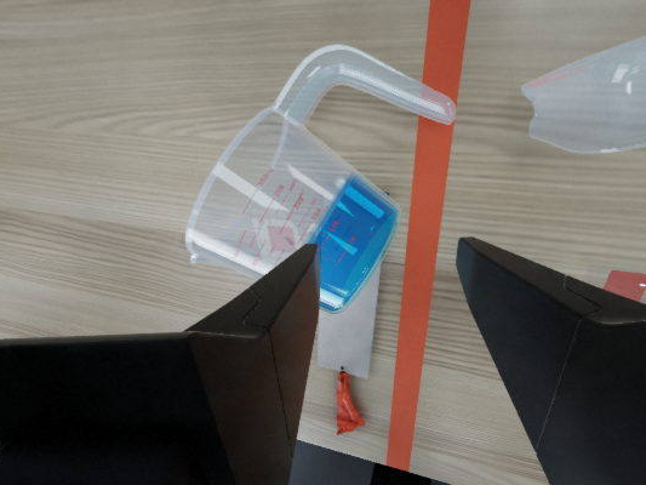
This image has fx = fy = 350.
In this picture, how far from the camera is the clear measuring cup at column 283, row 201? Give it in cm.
15.7 centimeters
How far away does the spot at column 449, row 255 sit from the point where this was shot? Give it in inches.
8.7 inches
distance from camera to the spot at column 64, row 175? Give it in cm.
31.1 centimeters
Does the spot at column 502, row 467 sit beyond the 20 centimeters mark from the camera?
yes
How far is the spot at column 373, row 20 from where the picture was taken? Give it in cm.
18.8 centimeters
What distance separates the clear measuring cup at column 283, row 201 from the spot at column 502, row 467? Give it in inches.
10.8 inches
